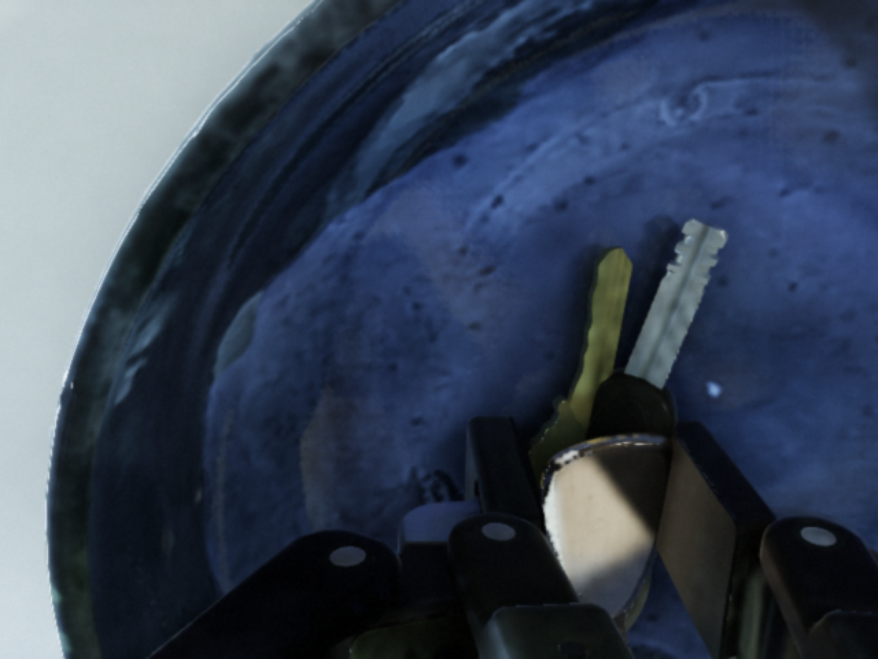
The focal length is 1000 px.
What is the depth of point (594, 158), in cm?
14.9
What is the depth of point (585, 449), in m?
0.155
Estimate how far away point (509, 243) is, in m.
0.155
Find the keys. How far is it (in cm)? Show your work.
Pixel: (597, 526)
Opposite edges: (552, 405), (672, 432)
Size in pixels = √((672 - 552)² + (432 - 405)²) = 123 px
True size ≈ 1.9 cm
Distance = focal length × true size / size in pixels = 1000 × 1.9 / 123 = 15.4 cm
